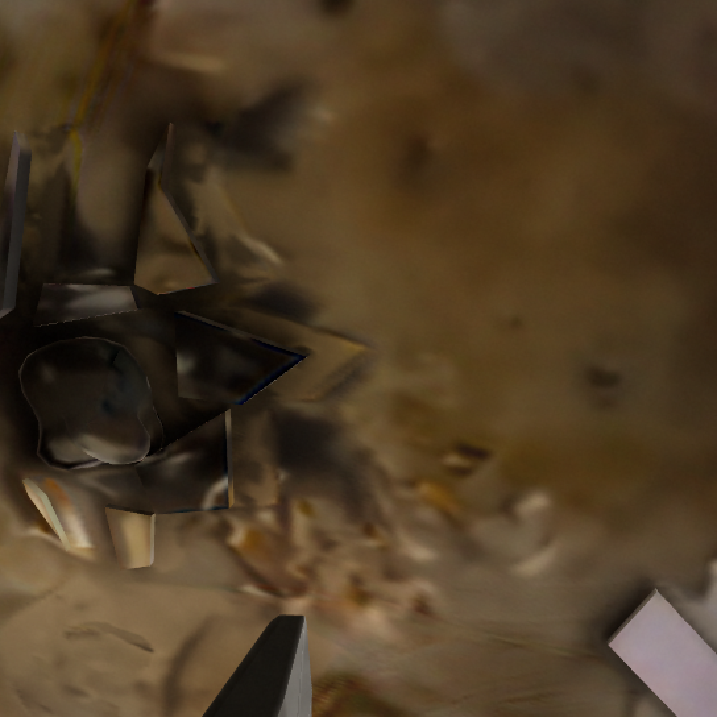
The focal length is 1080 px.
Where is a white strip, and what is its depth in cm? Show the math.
Position in the image: (696, 693)
Edge pixels: (659, 698), (711, 648)
Apparent span = sqrt((711 - 659)^2 + (698 - 648)^2) = 72 px
Actual span: about 1.8 cm
Distance from the camera = focal length * actual span / apparent span = 1080 * 1.8 / 72 = 27.0 cm
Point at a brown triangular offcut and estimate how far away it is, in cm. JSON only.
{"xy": [164, 268], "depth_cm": 25.6}
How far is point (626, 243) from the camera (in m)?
0.264
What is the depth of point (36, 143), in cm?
26.2
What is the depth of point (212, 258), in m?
0.264
